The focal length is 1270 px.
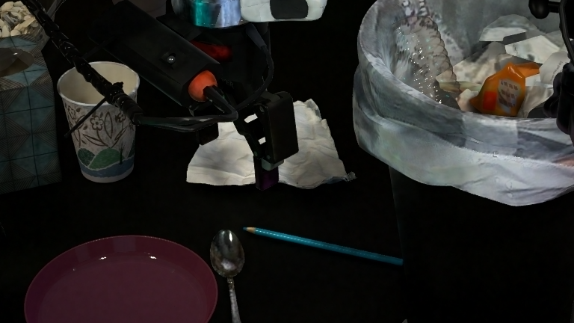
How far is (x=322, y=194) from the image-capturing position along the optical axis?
4.605 feet

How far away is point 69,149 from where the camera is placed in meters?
1.48

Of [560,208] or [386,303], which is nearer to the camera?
[560,208]

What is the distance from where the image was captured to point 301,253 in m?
1.32

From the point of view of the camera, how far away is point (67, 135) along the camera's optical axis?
1.00m

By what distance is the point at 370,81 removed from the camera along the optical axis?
3.614ft

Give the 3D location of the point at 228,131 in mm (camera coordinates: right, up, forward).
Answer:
(-68, 35, 1480)

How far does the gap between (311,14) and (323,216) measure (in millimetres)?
386

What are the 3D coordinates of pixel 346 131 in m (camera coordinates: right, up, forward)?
(0.070, 0.036, 1.504)

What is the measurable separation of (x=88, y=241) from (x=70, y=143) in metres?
0.18

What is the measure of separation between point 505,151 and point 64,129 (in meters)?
0.65

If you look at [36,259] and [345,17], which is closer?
[36,259]

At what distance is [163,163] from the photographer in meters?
1.45

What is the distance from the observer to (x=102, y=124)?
1.37 meters

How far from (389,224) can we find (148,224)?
0.26m

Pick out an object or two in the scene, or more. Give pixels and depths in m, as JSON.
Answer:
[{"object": "silver metal spoon", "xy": [231, 253], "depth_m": 1.315}, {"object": "blue pencil", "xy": [355, 253], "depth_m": 1.314}]

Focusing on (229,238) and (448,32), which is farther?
(229,238)

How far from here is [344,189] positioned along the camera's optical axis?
1411 mm
